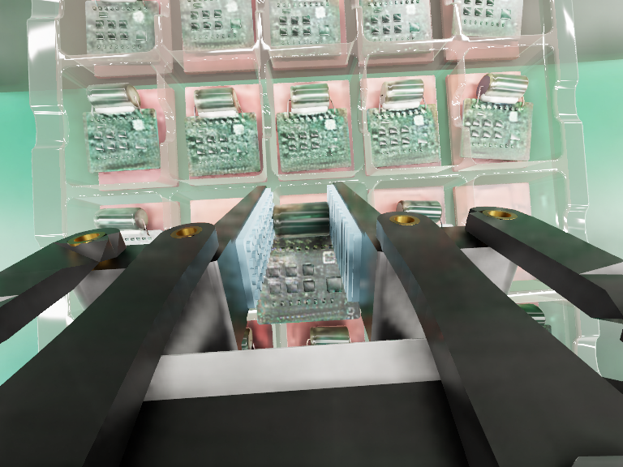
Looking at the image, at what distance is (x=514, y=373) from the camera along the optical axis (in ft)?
0.06

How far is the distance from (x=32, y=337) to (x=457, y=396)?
27.8 cm

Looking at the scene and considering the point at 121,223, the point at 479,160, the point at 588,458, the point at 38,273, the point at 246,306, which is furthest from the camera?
the point at 479,160

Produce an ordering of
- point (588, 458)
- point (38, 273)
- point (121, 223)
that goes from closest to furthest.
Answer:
point (588, 458)
point (38, 273)
point (121, 223)

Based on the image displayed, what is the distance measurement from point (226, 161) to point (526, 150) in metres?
0.22

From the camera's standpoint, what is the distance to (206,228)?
5.1 centimetres

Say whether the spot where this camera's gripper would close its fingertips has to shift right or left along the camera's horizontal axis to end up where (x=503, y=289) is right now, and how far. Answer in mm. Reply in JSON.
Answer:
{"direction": "right", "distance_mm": 46}

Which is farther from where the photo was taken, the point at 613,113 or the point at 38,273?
the point at 613,113

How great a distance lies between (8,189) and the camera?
0.18 m

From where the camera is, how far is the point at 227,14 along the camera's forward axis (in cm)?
17.5

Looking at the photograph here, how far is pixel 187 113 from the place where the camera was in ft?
0.59

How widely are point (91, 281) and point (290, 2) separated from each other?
0.22m

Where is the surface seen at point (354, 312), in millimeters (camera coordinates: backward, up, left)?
(-120, -40, -22)

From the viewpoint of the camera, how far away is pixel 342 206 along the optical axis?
3.22 inches

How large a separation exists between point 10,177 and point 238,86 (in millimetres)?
185

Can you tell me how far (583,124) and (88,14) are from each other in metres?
0.38

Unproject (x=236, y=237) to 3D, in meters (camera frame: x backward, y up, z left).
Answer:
(-0.061, -0.001, 0.019)

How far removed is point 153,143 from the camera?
0.17 metres

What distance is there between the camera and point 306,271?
11.8cm

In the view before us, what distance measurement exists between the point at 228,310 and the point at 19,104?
0.27 m

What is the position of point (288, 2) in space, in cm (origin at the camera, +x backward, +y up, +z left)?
(-17.6, 17.0, 1.7)

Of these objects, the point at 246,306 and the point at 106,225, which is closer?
the point at 246,306

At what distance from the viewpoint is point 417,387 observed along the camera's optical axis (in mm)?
23

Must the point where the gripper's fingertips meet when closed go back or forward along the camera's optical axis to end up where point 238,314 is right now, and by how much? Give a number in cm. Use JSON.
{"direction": "back", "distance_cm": 5.8}

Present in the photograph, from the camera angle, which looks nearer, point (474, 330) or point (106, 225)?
point (474, 330)

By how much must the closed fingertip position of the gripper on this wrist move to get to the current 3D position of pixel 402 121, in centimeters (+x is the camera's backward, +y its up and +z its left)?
(-5.9, 7.1, -7.2)

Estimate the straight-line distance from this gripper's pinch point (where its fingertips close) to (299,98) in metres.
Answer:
0.10
